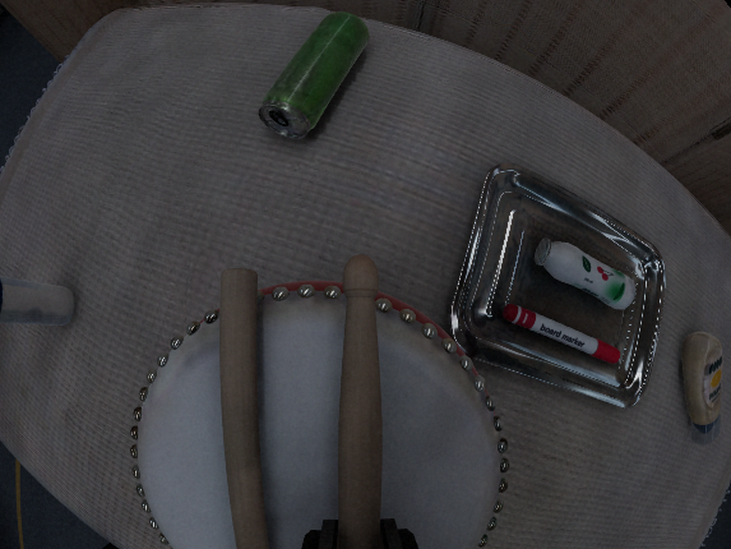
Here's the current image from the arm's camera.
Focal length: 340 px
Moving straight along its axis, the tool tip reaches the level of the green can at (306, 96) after 10.9 centimeters.
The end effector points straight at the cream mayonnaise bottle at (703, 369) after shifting 41.5 centimeters to the right and 3.5 centimeters up.
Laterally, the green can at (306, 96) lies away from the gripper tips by 4.0 centimeters to the left.
